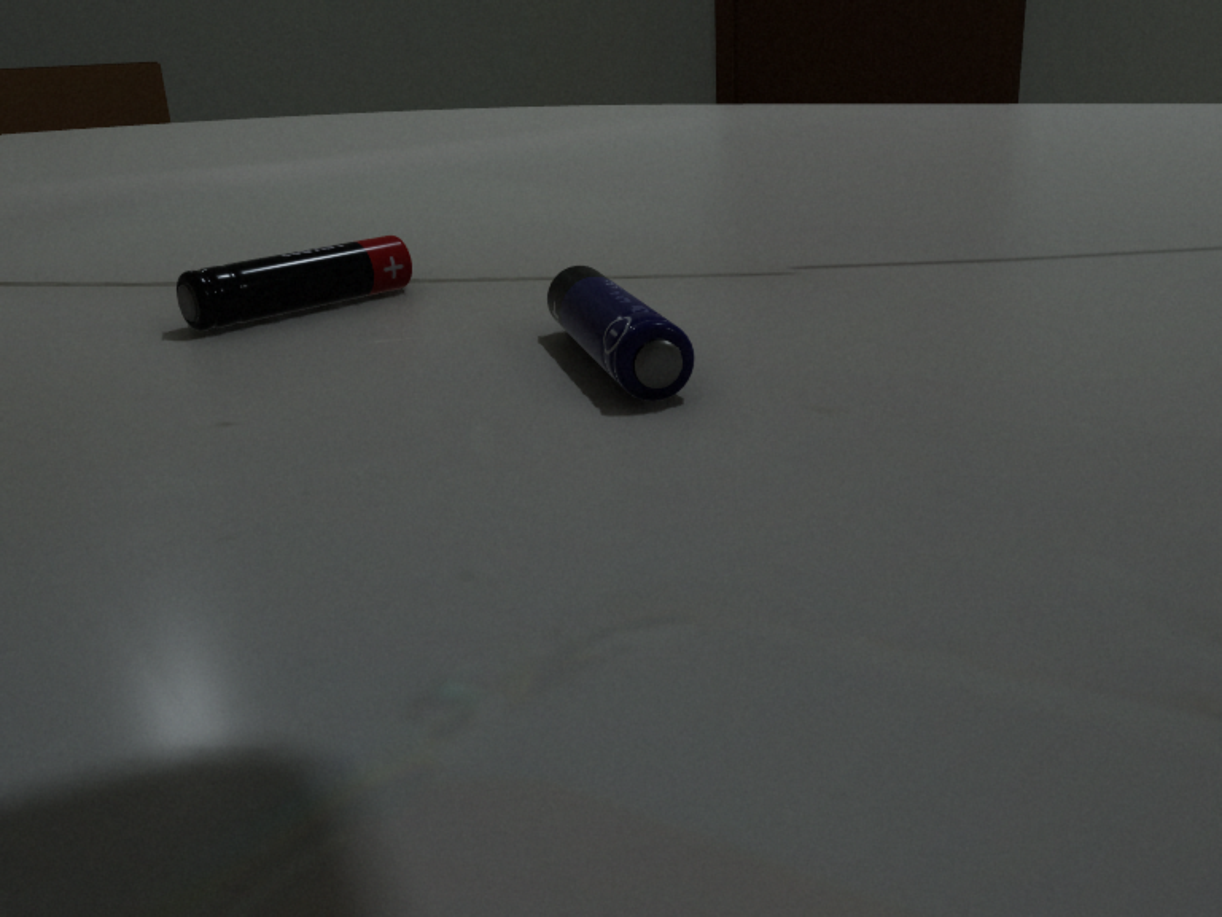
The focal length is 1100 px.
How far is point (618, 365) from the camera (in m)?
0.14
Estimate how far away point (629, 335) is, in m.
0.14
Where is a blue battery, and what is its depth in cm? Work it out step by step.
Location: (618, 323)
Edge pixels: (593, 359), (644, 304)
Span in pixels = sqrt((644 - 593)^2 + (359 - 304)^2) = 75 px
Physical span ≈ 1.0 cm
Distance = focal length * physical span / span in pixels = 1100 * 1.0 / 75 = 14.7 cm
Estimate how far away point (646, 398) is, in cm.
13.8
